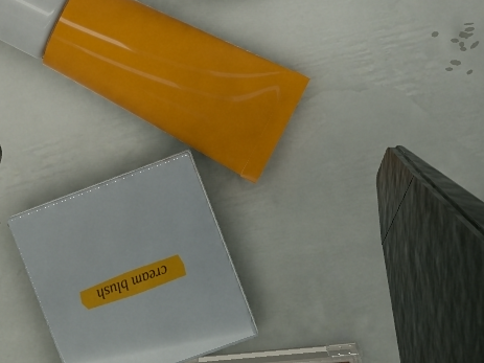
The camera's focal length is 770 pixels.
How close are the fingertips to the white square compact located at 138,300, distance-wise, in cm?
15.2 centimeters

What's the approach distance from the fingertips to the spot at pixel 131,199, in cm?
5.4 centimeters

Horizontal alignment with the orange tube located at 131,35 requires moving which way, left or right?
Left

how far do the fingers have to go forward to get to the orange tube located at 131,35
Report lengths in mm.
95 millimeters

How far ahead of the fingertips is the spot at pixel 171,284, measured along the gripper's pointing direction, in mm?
31 millimeters

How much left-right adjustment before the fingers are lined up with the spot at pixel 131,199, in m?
0.023 meters to the left

